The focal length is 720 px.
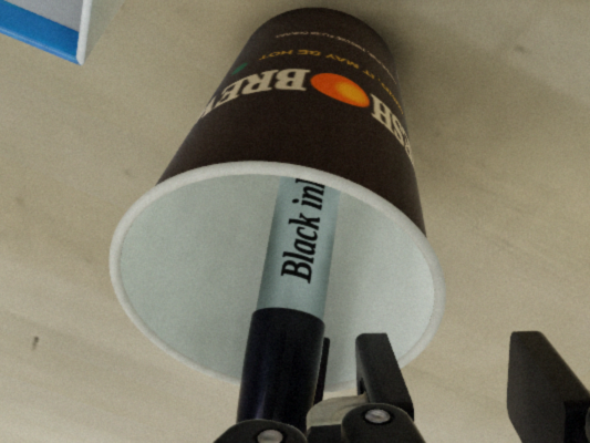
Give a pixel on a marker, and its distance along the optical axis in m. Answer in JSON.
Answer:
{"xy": [310, 229], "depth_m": 0.219}

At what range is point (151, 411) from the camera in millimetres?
441

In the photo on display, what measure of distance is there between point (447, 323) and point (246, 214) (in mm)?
144

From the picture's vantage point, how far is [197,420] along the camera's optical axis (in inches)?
17.38

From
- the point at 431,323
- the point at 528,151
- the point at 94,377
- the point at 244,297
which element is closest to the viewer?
the point at 431,323

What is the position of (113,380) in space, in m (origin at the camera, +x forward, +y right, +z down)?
(0.422, -0.106, 0.093)

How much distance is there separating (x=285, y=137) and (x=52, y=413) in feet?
1.143

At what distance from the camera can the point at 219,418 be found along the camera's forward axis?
437 millimetres

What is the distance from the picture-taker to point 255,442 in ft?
0.376

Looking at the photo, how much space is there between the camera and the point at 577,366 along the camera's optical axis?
36.3 centimetres

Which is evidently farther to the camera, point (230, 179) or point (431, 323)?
point (230, 179)

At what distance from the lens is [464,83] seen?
262 mm

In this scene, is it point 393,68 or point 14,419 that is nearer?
point 393,68

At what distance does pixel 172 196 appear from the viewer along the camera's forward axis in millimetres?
222

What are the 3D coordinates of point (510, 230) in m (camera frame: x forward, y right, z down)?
(0.307, 0.093, 0.004)

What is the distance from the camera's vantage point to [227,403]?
42.5 cm

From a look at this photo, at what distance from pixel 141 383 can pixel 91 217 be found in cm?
13.1

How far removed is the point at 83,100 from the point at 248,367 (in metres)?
0.142
